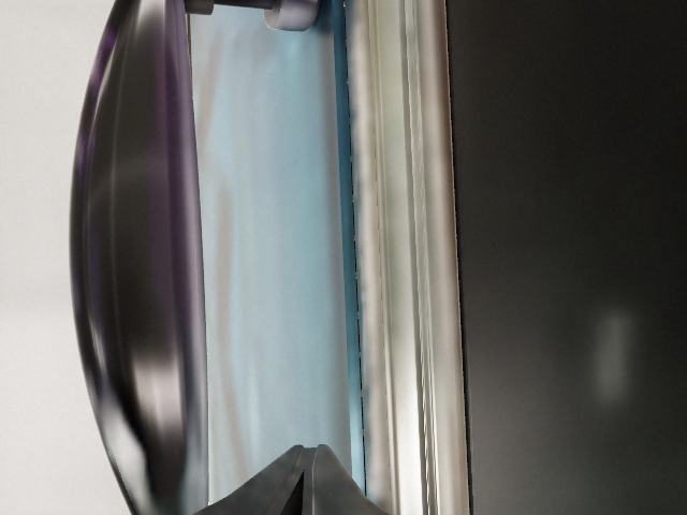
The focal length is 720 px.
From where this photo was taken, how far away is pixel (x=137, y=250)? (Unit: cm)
Close to 13.8 centimetres.
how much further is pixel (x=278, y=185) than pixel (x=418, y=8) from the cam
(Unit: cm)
It's 4.1 centimetres deeper.
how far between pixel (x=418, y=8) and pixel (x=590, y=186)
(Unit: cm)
Around 5.5 centimetres.
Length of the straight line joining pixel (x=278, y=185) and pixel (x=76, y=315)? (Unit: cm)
About 6.9 centimetres.
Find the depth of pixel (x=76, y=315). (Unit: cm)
Its depth is about 13.7 centimetres.
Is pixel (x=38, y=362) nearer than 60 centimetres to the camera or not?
Yes
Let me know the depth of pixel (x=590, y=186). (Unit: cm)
That's 16.2 centimetres.
